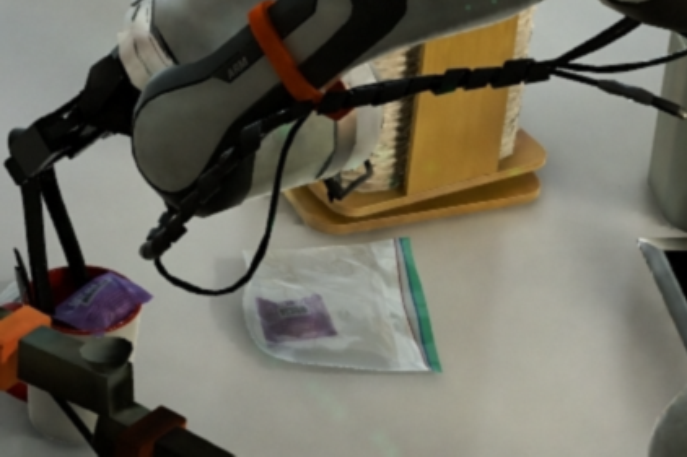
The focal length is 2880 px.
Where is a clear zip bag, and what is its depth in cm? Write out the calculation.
Location: (352, 322)
Edge pixels: (246, 320), (426, 304)
Span in pixels = sqrt((426 - 246)^2 + (320 - 304)^2) = 181 px
Physical span ≈ 15.4 cm
Depth = focal length * physical span / span in pixels = 2880 * 15.4 / 181 = 245.0 cm
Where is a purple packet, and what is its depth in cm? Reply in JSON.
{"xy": [114, 291], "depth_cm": 214.3}
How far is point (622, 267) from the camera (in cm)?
247.0
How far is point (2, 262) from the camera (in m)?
2.367
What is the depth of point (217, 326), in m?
2.327
